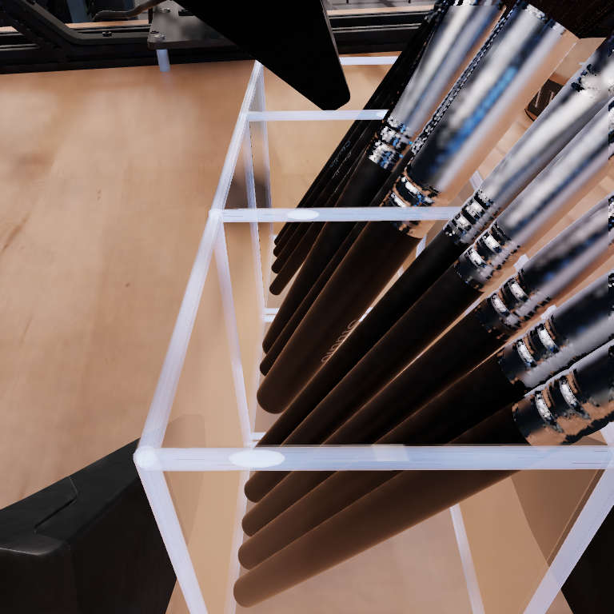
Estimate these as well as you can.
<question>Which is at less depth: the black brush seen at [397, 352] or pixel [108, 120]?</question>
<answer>The black brush seen at [397, 352] is closest.</answer>
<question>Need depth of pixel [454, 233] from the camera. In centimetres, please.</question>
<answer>Around 10.1 cm.</answer>
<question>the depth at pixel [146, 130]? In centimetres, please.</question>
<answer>It's about 37.7 cm away.</answer>
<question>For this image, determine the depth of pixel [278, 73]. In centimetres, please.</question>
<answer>I'd say 19.1 cm.</answer>
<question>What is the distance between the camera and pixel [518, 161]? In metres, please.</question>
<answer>The camera is 0.093 m from pixel [518, 161].</answer>
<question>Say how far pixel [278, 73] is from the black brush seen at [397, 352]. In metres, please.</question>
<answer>Around 0.132 m, point to point.</answer>
